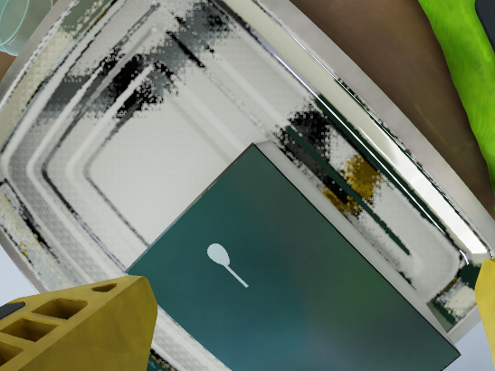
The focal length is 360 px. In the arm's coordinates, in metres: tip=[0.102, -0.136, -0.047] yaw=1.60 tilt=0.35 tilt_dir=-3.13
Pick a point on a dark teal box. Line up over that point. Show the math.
Dark teal box: at (293, 252)
Where the gripper would land: (311, 237)
Error right in the image: about -0.007 m
Error up in the image: about -0.006 m
Image right, in the arm's axes = (cos(yaw), sin(yaw)) = (cos(1.60), sin(1.60)) = (-0.029, 1.000)
Image up, in the arm's axes = (-sin(yaw), cos(yaw)) = (-1.000, -0.029)
Move = error right * image right + error up * image up = -0.007 * (-0.029, 1.000) + (-0.006) * (-1.000, -0.029) = (0.006, -0.007) m
Goal = tip + move = (0.102, -0.136) + (0.006, -0.007) = (0.108, -0.143) m
Length of the move = sqrt(0.006^2 + (-0.007)^2) = 0.009 m
Lined up before the move (within 0.02 m)? 0.009 < 0.02, so yes
